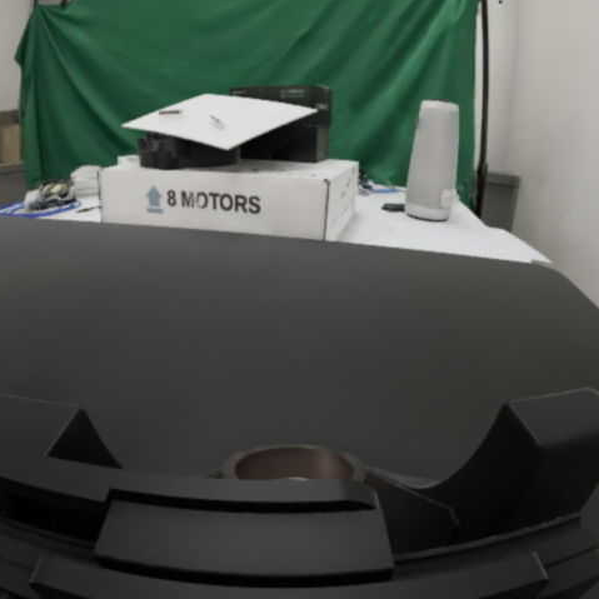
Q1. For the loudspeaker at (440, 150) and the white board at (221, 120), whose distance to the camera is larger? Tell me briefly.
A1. The loudspeaker is more distant.

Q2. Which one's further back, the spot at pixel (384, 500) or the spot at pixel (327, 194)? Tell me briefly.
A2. The spot at pixel (327, 194) is the farther one.

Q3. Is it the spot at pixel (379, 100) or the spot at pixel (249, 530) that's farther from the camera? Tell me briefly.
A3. The spot at pixel (379, 100) is farther.

